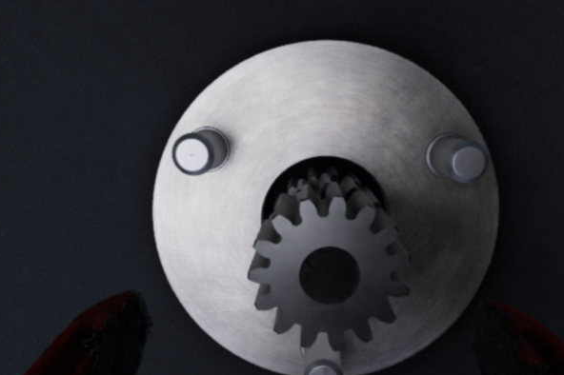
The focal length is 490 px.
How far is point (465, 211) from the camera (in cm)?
19.3
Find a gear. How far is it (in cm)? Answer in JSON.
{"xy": [369, 270], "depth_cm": 12.6}
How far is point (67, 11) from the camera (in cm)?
18.7
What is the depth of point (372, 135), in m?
0.187
